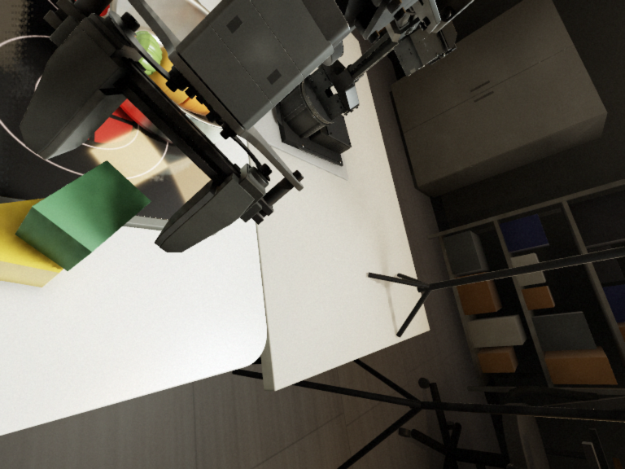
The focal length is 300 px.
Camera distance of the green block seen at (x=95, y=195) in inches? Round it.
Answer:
5
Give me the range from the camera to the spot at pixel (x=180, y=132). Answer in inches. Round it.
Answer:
5
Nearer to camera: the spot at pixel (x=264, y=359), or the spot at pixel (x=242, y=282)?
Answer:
spot at pixel (x=242, y=282)
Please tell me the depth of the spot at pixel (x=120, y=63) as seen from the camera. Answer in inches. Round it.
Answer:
4
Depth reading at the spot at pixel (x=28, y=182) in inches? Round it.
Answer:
7
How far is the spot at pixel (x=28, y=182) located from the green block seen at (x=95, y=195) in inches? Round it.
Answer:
3
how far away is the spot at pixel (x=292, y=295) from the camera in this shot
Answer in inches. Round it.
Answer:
19
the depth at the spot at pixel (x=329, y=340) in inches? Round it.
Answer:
21
